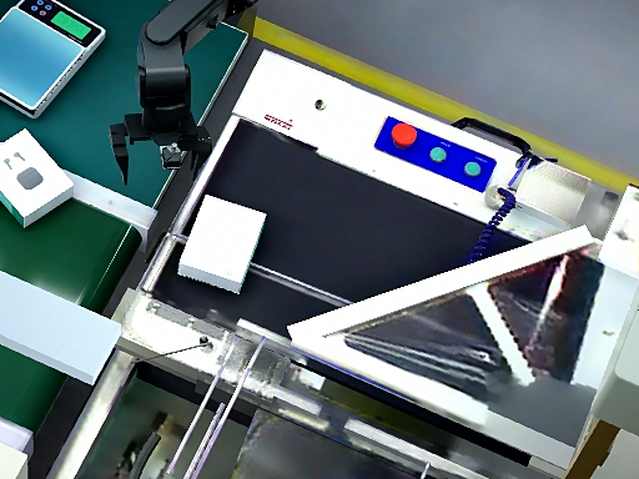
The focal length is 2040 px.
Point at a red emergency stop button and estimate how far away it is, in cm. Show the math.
Position in the image: (402, 135)
Edges: (391, 134), (416, 134)
Apparent size = 416 − 391 = 25 px
Physical size ≈ 3.9 cm
Distance from the camera = focal length × physical size ÷ apparent size = 2040 × 3.9 ÷ 25 = 318.2 cm
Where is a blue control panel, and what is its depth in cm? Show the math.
Position in the image: (448, 167)
Edges: (380, 130), (490, 177)
Apparent size = √((490 − 380)² + (177 − 130)²) = 120 px
Physical size ≈ 19.0 cm
Distance from the camera = focal length × physical size ÷ apparent size = 2040 × 19.0 ÷ 120 = 323.0 cm
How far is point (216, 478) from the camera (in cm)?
317.9
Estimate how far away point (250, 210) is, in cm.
312.6
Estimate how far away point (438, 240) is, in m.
3.192
